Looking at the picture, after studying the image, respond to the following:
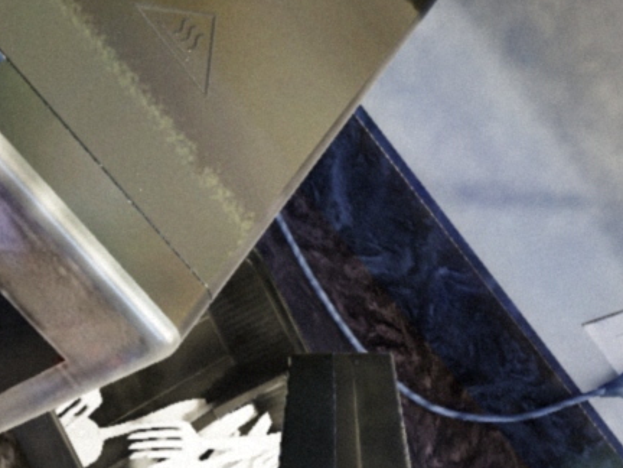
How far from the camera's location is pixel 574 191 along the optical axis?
818 mm

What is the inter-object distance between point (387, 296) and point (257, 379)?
256mm

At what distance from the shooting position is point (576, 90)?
0.762 metres

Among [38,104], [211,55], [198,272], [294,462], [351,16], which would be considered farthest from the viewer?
[351,16]

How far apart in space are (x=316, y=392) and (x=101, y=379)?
234 mm

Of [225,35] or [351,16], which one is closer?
[225,35]

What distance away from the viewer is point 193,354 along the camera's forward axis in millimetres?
729

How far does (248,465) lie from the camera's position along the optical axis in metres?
0.695

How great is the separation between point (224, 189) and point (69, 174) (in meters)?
0.063

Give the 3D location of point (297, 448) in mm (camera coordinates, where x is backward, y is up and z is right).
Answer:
(-71, -17, -1)

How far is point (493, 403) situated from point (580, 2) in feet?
1.501

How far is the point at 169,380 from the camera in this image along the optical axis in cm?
70.2

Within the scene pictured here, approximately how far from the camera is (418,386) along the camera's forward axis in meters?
0.931

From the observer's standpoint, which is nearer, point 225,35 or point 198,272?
point 198,272

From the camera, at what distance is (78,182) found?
0.906 feet

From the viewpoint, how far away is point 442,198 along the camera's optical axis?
0.878m

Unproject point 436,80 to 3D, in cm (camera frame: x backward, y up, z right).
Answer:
(-80.7, 13.9, 11.3)

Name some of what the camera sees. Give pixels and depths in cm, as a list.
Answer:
- fork (93, 403): 62.1 cm
